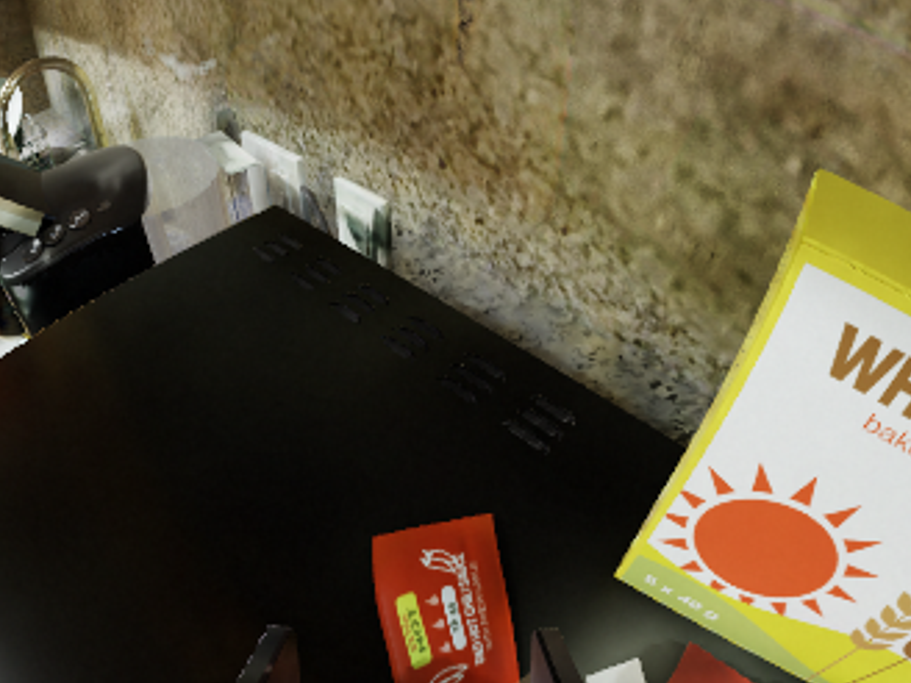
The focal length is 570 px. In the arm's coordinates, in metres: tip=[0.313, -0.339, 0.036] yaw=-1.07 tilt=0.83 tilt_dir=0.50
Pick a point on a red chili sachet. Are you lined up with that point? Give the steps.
Red chili sachet: pixel (434, 592)
Where the gripper would land if it went straight down: (416, 662)
Offset right in the picture: about 0.006 m
Offset up in the picture: about 0.026 m
Picture right, in the arm's axes = (cos(yaw), sin(yaw)) = (cos(-1.07), sin(-1.07)) = (0.480, -0.877)
Picture up, in the arm's axes = (-sin(yaw), cos(yaw)) = (0.877, 0.480)
Move = offset right * picture right + offset up * picture up = 0.006 * (0.480, -0.877) + 0.026 * (0.877, 0.480) = (0.026, 0.007) m
Target = tip + move = (0.313, -0.339) + (0.026, 0.007) = (0.339, -0.332) m
Distance to move = sqrt(0.026^2 + 0.007^2) = 0.027 m
Lined up (within 0.02 m)? 0.027 >= 0.02, so no
